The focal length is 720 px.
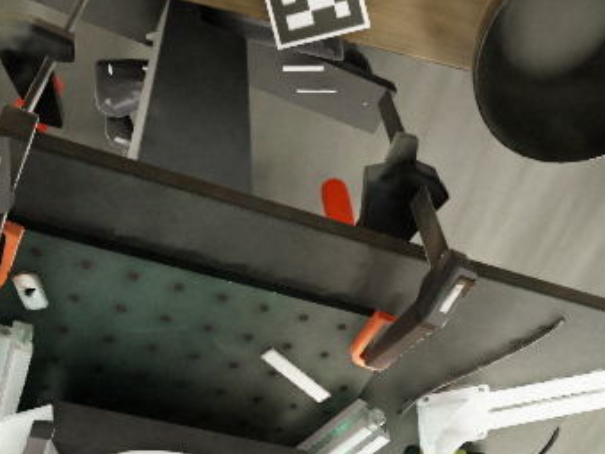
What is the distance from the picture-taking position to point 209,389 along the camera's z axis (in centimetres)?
46.1

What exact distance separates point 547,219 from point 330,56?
741mm

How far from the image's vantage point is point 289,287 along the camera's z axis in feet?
1.408

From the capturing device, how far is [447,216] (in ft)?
4.558

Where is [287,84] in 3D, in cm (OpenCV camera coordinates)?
(-1.8, -19.5, 99.7)

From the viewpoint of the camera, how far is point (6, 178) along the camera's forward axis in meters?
0.323

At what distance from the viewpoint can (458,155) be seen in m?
1.310

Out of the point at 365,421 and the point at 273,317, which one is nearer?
the point at 273,317

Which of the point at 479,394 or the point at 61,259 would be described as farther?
the point at 479,394

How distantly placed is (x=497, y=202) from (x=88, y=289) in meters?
1.096

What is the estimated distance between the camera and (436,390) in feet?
1.620

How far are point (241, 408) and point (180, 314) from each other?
92 mm

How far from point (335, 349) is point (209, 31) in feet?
1.729

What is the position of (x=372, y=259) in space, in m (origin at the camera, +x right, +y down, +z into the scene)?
(0.043, 0.019, 0.422)

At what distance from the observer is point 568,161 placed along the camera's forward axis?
1.765ft

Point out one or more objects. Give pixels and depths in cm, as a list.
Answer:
- black bowl [589, 34]: 54.9 cm
- white bracket [440, 421]: 48.5 cm

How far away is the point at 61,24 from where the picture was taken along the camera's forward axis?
1.129 metres

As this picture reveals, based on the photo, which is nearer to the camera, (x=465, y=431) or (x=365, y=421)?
(x=365, y=421)
